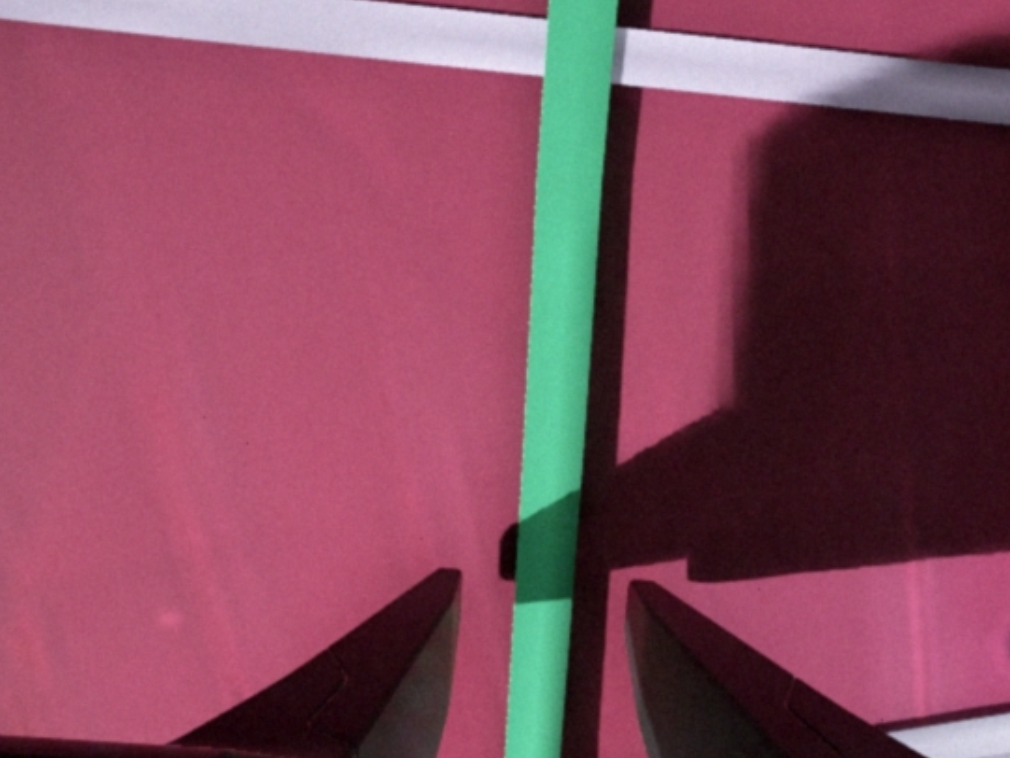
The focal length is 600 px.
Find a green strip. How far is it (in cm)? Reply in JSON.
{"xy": [568, 101], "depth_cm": 9.2}
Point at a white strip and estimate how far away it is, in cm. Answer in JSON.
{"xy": [351, 30], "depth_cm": 9.1}
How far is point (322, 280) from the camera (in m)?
0.10
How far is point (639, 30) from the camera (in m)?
0.09
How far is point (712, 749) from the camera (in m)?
0.07
